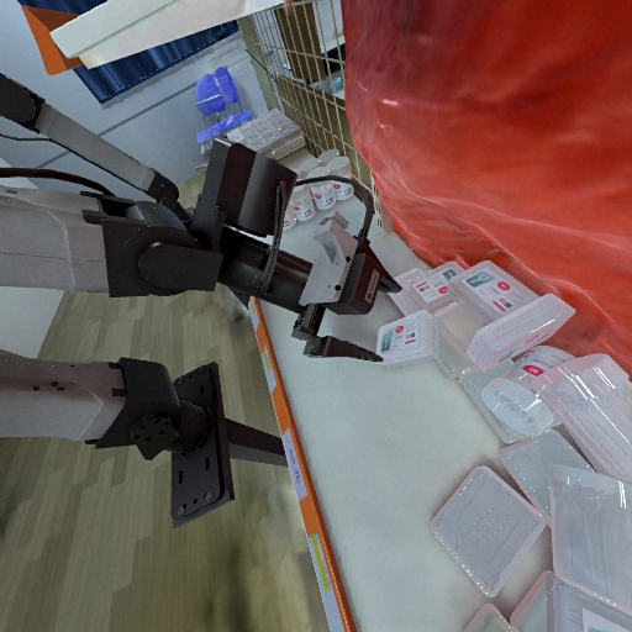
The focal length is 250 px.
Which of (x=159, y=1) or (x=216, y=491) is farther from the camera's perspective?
(x=216, y=491)

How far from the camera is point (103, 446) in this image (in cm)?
24.2

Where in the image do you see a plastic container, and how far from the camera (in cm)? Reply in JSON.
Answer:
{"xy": [557, 472], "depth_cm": 19.9}

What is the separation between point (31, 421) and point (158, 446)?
0.372ft

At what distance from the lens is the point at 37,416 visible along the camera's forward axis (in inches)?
7.86

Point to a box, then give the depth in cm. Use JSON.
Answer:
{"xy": [475, 515], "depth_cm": 22.4}

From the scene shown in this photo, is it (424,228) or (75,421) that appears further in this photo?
(424,228)

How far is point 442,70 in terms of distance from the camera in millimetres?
167

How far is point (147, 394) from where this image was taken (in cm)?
25.3

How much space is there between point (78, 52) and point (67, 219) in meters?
0.21

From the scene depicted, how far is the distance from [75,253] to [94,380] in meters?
0.14

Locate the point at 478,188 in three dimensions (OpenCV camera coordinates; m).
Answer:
(0.126, -0.099, 0.192)

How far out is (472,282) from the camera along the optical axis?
292mm

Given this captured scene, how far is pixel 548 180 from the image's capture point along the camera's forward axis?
0.14 m

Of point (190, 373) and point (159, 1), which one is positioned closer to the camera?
point (159, 1)

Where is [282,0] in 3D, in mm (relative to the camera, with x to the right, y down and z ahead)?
(-33, -310, 242)

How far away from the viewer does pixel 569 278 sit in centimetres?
19.3

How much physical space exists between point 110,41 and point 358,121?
0.25 m

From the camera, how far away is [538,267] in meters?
0.21
